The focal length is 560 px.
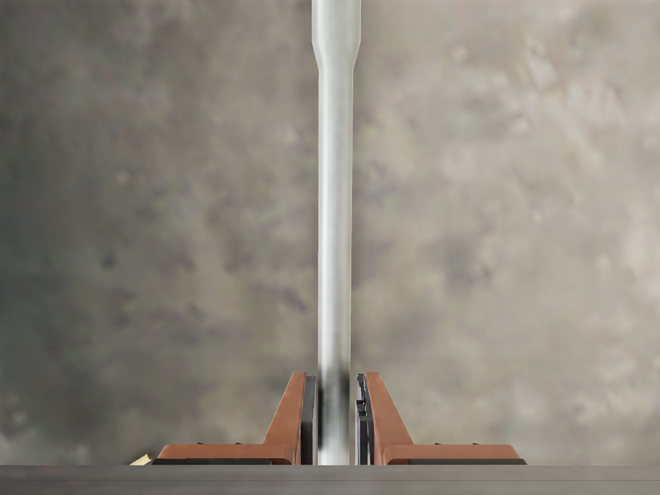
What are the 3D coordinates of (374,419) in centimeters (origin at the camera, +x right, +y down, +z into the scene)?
(1.1, 4.3, 14.3)

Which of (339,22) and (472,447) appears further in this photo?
(339,22)

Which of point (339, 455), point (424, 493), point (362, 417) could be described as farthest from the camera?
point (339, 455)

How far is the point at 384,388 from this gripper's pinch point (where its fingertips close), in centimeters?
2.4

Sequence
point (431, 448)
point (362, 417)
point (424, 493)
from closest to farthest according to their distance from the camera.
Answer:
point (424, 493), point (431, 448), point (362, 417)

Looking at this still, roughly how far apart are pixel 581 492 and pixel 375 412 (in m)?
0.061

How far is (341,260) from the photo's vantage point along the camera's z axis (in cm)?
16.9

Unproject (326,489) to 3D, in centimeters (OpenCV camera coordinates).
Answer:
(-0.1, 4.0, 9.4)

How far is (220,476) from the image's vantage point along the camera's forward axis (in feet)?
0.322

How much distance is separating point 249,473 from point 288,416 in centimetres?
4.4

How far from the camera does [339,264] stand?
0.169 metres

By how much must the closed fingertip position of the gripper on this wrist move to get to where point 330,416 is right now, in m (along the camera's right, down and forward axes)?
(-0.002, 0.000, -0.004)

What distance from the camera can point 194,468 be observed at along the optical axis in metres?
0.101

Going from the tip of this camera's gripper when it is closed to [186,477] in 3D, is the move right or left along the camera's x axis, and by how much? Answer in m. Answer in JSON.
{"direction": "left", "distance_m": 0.027}

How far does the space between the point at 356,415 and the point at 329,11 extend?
112 millimetres

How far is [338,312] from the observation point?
6.71 inches

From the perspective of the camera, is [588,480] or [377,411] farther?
[377,411]

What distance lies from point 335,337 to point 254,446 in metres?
0.060

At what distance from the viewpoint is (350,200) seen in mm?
169

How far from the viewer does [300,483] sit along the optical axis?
9.6cm

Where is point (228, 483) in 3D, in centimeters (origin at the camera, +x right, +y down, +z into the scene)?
(-1.7, 4.0, 9.6)

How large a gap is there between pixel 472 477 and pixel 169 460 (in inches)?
2.26

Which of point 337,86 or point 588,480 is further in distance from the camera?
point 337,86

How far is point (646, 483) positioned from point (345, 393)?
9.3 cm

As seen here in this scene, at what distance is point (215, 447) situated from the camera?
0.379 feet

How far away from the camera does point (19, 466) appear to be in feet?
0.334

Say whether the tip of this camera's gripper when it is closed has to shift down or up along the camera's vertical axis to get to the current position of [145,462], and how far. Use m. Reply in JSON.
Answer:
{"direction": "down", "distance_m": 0.031}
